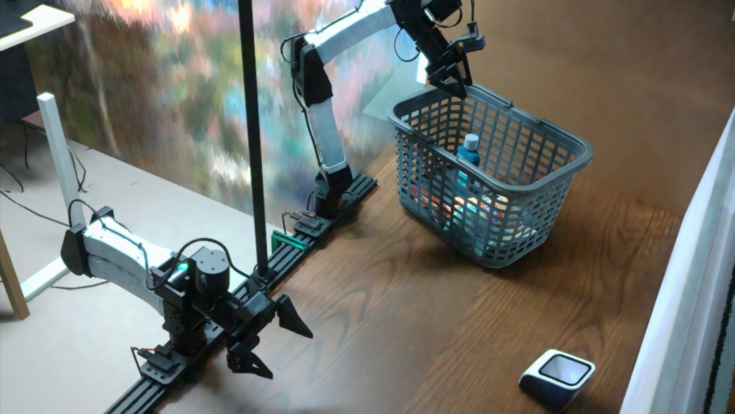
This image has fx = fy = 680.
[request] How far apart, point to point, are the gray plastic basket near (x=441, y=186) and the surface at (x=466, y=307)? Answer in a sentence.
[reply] They're about 0.3 m apart.
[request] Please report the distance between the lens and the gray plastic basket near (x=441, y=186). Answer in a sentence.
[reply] That's 1.6 m.
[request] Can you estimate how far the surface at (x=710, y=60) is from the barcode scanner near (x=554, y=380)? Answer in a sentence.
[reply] It comes to 0.9 m.
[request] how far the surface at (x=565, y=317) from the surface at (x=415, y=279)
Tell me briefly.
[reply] 0.3 m or so.
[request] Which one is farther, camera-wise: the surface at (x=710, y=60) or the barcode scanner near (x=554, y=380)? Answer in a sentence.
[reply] That's the surface at (x=710, y=60).
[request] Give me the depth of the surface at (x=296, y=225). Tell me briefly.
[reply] 1.6 m from the camera.
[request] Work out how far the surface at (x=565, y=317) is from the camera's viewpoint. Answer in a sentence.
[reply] That's 1.5 m.
